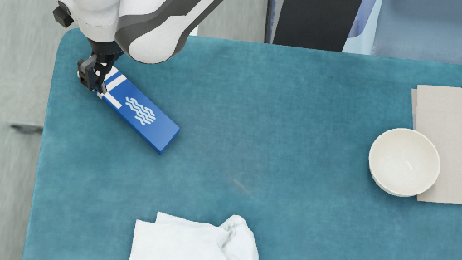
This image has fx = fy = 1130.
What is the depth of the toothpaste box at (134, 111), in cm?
195.2
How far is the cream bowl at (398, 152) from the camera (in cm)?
183.0
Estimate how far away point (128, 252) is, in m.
1.849
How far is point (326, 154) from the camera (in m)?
1.918
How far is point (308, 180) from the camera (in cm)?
190.0
